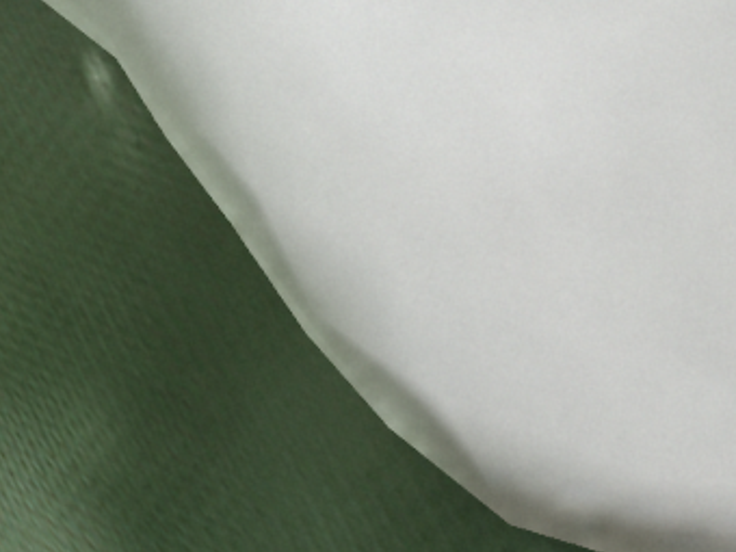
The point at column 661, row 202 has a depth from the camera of 0.149 m.
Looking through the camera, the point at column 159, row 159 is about 0.221 m away.
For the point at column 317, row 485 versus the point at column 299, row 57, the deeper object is the point at column 317, row 485.
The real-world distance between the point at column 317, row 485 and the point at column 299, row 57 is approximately 0.068 m.
